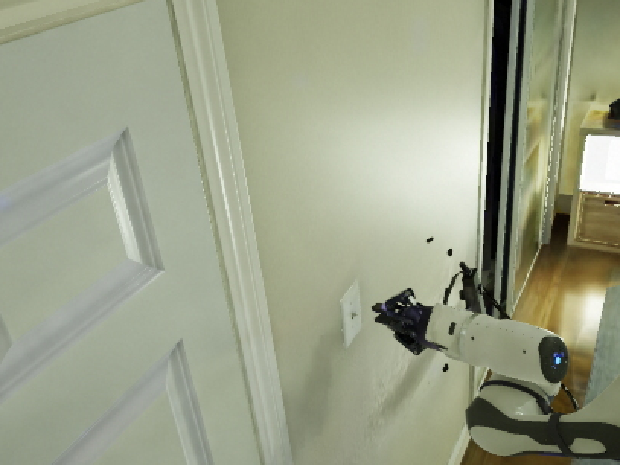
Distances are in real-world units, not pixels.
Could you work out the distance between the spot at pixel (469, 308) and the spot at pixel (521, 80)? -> 185.2 cm.
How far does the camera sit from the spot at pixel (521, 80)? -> 263.8 cm.
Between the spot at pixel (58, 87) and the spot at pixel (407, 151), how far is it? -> 99.4 cm.
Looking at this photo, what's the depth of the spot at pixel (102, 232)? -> 61.8 cm.
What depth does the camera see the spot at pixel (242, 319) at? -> 88.3 cm.
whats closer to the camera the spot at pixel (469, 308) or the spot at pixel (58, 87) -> The spot at pixel (58, 87).
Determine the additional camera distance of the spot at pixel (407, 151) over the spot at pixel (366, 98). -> 25.2 cm.
